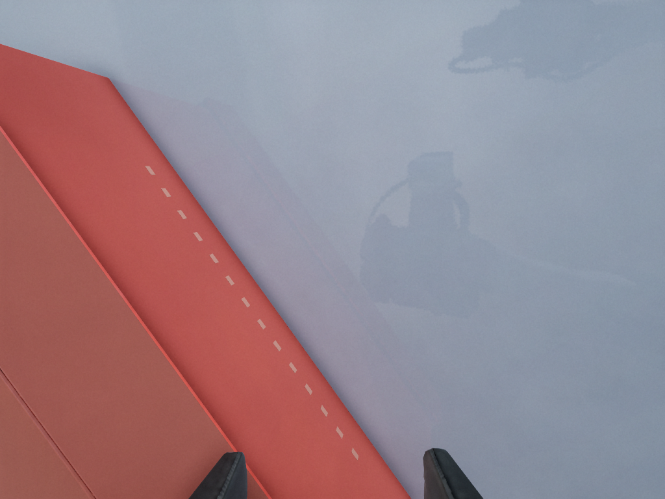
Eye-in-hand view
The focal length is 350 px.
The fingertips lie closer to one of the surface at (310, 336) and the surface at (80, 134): the surface at (310, 336).
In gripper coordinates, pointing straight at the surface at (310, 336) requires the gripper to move down.
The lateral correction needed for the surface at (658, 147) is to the right.
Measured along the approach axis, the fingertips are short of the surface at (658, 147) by 3.0 inches.
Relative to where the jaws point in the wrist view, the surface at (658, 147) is 2.8 inches up.
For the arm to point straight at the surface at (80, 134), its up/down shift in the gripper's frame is 3.0 inches up.
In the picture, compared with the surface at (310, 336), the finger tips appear lower.
